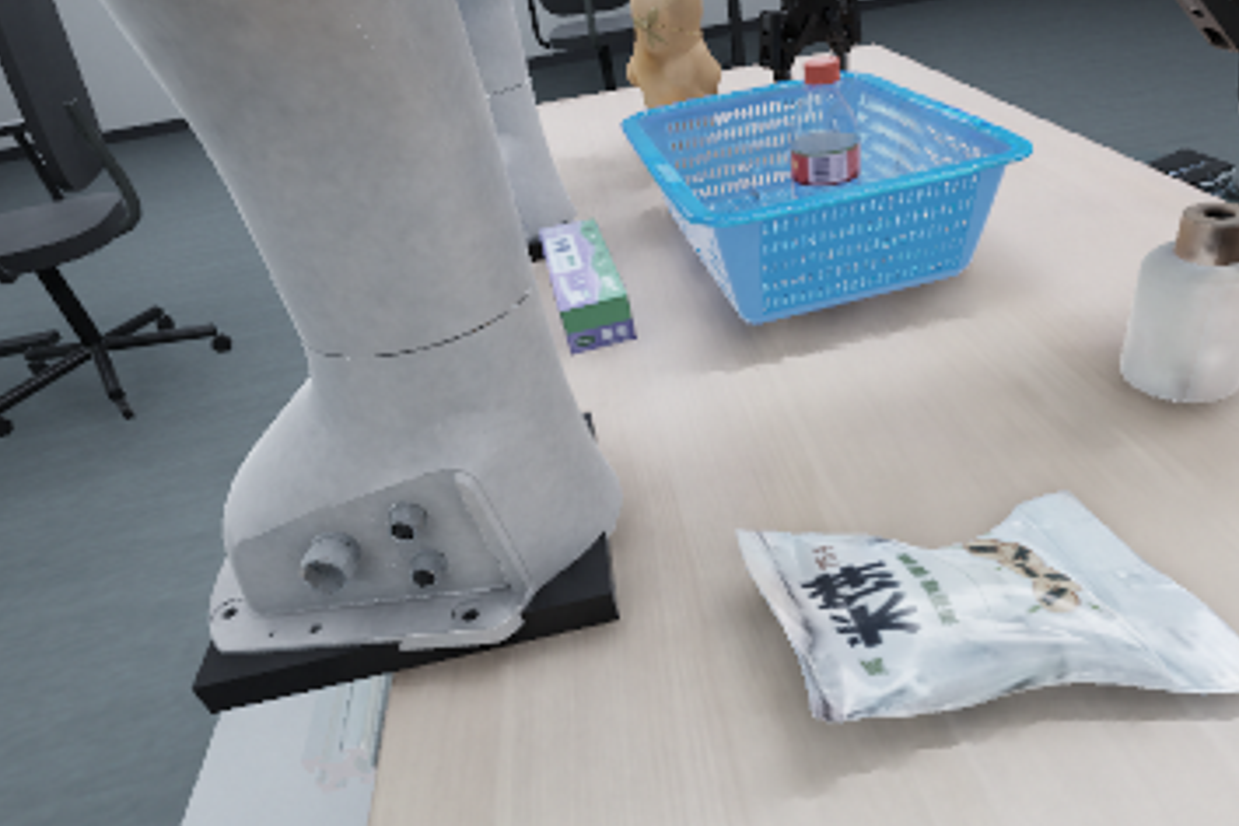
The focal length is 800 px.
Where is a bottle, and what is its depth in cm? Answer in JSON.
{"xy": [820, 110], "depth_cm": 63.1}
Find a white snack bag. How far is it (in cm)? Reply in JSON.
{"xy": [999, 621], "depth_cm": 33.9}
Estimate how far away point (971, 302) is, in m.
0.632
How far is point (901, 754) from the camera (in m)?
0.331
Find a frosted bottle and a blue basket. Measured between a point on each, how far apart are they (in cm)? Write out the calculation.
Frosted bottle: pixel (1205, 362), depth ≈ 47.4 cm
Blue basket: pixel (733, 239), depth ≈ 57.8 cm
Gap across the image ≈ 29.4 cm
Depth gap = 57.8 − 47.4 = 10.4 cm
Total distance = √(gap across the image² + depth gap²) = √(29.4² + 10.4²) = 31.2 cm
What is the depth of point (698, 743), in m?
0.346
